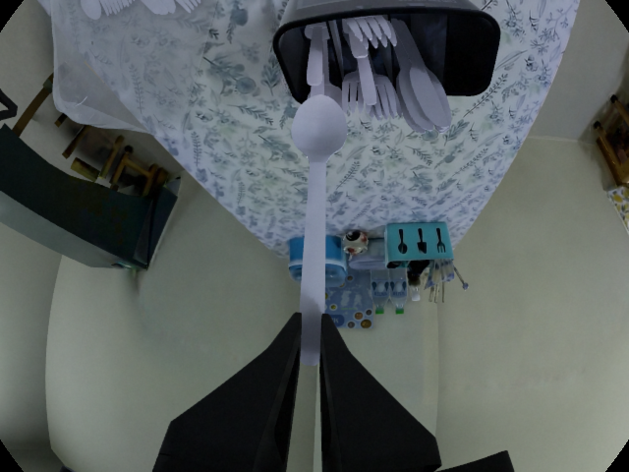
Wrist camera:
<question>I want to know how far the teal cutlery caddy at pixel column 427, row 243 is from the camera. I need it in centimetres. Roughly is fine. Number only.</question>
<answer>67</answer>
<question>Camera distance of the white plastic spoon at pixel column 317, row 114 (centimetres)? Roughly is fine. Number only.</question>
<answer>15</answer>
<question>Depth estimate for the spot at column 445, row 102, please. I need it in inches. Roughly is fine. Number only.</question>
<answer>7</answer>
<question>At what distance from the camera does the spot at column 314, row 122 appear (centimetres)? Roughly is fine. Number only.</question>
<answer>15</answer>
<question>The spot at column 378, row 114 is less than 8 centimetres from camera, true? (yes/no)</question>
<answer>No</answer>
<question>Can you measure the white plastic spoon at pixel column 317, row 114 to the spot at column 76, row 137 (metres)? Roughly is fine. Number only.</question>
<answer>1.66</answer>
